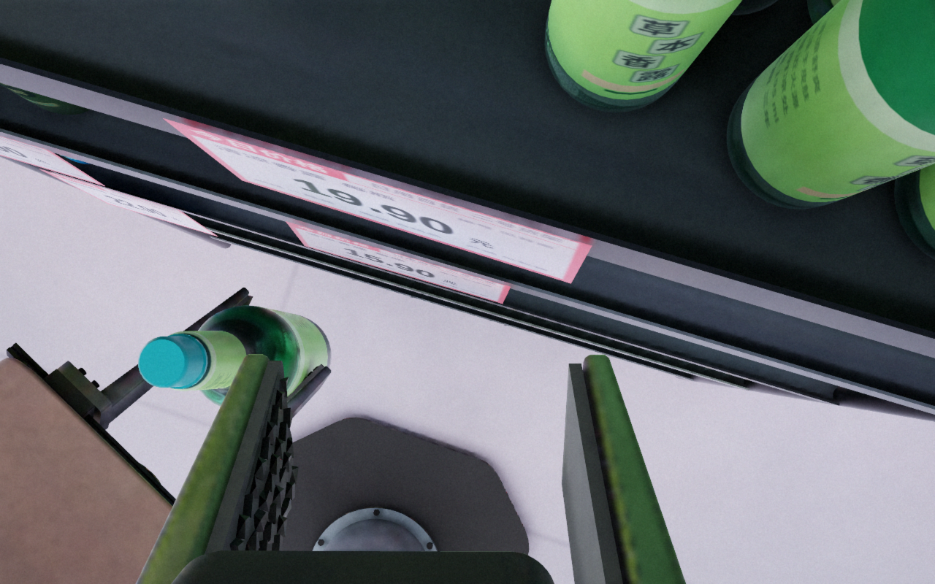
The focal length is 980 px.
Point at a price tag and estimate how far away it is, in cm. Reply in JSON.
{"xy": [491, 237], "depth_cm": 34.9}
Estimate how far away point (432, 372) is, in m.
1.59
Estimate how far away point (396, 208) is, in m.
0.35
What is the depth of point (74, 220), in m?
1.60
